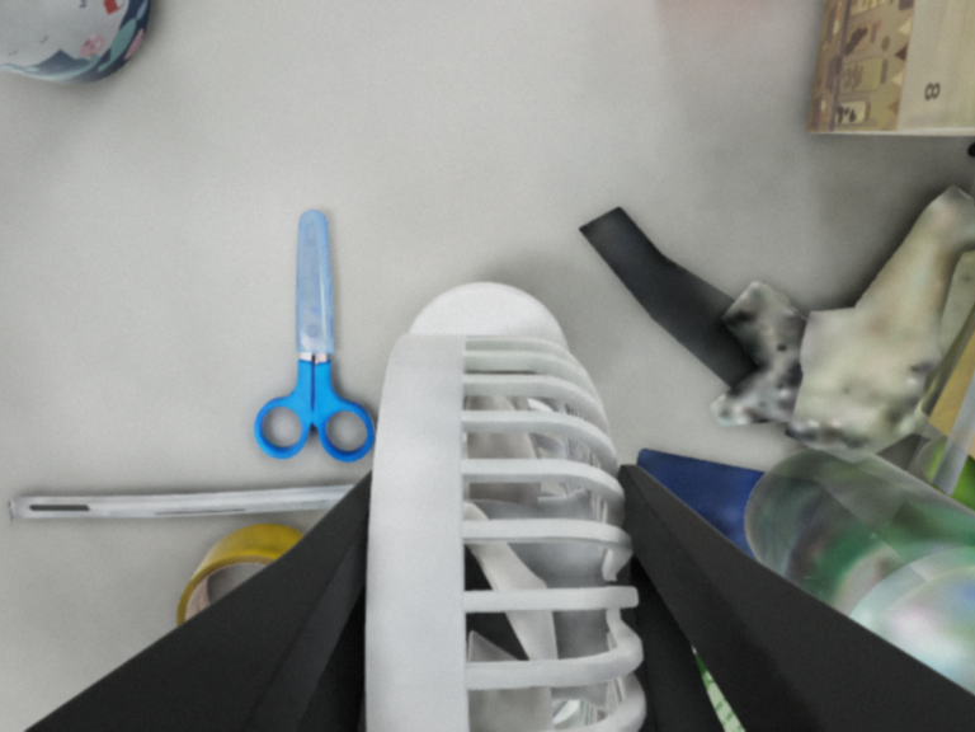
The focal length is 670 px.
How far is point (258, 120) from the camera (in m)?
0.304
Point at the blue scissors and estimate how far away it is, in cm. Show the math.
Location: (300, 402)
Endpoints: (285, 396), (365, 454)
Apparent span = √((365 - 285)² + (454 - 396)²) = 99 px
True span ≈ 5.0 cm
Depth = focal length · true span / apparent span = 670 · 5.0 / 99 = 33.8 cm
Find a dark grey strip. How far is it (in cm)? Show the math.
Location: (702, 324)
Endpoints: (593, 220), (757, 365)
Apparent span = √((757 - 593)² + (365 - 220)²) = 219 px
True span ≈ 10.6 cm
Depth = focal length · true span / apparent span = 670 · 10.6 / 219 = 32.4 cm
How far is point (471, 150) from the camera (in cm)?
30.2
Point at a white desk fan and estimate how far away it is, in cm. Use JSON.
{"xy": [457, 536], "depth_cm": 8.9}
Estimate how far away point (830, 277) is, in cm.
30.9
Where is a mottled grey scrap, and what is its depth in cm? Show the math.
Location: (775, 352)
Endpoints: (751, 424), (770, 287)
Apparent span = √((770 - 751)² + (424 - 287)²) = 138 px
True span ≈ 6.6 cm
Depth = focal length · true span / apparent span = 670 · 6.6 / 138 = 32.0 cm
